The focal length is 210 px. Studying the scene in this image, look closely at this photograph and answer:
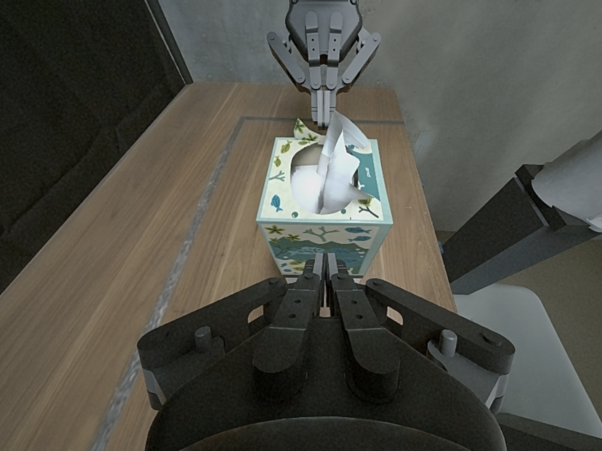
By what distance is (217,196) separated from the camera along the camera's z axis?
483mm

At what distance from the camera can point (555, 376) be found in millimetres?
599

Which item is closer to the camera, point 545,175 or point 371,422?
point 371,422

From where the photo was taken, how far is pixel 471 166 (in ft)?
2.968

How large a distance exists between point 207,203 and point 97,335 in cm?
26.5

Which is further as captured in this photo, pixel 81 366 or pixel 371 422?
pixel 81 366

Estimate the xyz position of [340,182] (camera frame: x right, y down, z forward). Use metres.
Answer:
(0.032, -0.033, 0.153)

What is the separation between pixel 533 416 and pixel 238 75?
58.05 inches

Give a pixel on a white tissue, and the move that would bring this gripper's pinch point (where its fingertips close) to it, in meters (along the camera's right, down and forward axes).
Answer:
(333, 161), offset (0.005, -0.075, -0.009)

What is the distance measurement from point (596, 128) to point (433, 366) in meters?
1.352

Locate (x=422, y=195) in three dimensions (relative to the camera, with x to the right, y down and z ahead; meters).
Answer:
(0.276, -0.067, 0.433)

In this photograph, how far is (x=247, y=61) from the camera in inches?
28.81

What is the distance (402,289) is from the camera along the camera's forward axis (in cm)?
9.6

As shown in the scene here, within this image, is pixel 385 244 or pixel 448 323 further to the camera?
pixel 385 244

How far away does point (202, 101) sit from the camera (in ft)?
2.357

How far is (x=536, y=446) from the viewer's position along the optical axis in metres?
0.367

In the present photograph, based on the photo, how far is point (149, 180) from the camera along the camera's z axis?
0.528 meters

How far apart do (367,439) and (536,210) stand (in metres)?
0.623
